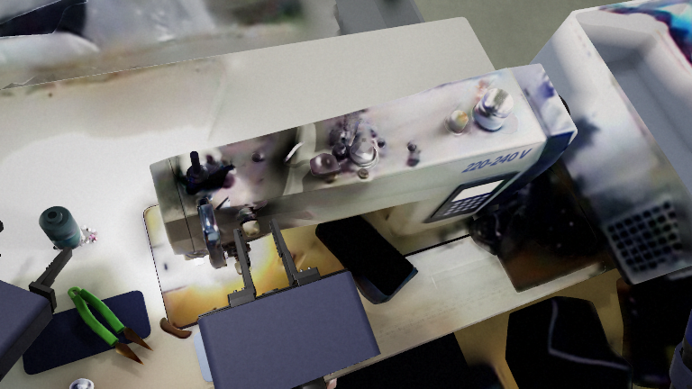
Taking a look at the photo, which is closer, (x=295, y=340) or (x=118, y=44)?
(x=295, y=340)

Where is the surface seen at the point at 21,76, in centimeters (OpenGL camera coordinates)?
(-54.7, 19.9, -82.3)

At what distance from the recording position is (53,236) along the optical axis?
62.8 cm

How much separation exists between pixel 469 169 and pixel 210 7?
661 mm

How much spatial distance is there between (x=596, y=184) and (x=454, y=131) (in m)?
0.40

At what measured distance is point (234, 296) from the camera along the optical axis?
450 millimetres

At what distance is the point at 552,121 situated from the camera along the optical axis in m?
0.64

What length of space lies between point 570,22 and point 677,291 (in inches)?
23.15

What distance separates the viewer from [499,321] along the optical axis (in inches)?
48.90

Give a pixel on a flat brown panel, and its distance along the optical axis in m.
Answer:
(515, 255), 0.812 m

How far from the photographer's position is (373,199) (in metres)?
0.58

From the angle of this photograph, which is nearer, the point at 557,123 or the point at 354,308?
the point at 354,308

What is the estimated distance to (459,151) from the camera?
23.03 inches

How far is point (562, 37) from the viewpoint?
0.83m

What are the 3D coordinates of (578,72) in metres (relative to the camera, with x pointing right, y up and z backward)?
(0.389, 0.205, -0.820)

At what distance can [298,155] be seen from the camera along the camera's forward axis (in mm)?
537

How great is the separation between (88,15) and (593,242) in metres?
1.00

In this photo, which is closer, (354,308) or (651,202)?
(354,308)

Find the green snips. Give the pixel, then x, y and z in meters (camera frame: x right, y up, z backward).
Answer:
(82,308), at (-0.344, -0.149, -0.639)
